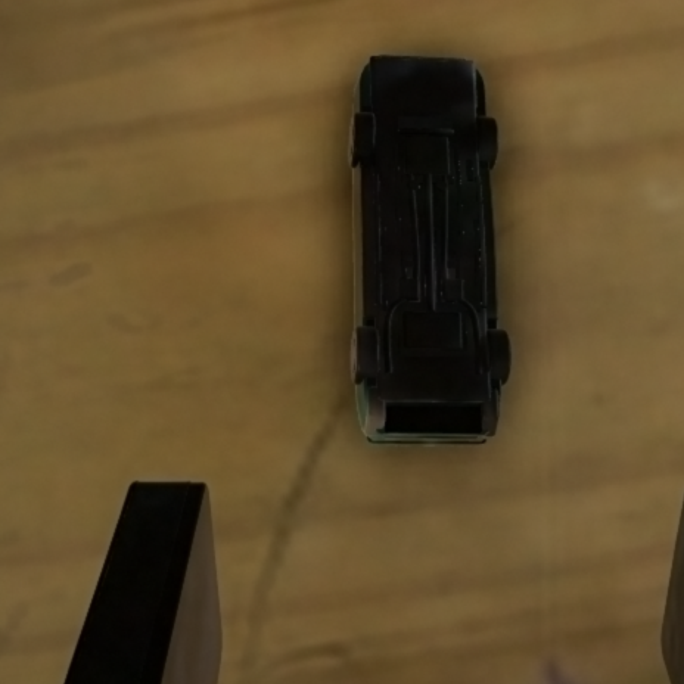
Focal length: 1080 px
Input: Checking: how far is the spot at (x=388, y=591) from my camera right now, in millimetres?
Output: Looks like 200 millimetres.
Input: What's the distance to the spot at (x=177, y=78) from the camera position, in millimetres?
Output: Estimated at 211 millimetres.
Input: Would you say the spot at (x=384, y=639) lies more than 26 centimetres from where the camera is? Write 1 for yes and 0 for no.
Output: 0
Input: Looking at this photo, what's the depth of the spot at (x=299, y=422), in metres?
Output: It's roughly 0.204 metres from the lens.
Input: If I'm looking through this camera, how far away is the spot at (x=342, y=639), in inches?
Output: Its depth is about 7.9 inches.
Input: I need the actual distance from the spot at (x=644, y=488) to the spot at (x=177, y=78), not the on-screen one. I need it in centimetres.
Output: About 11.8 centimetres.
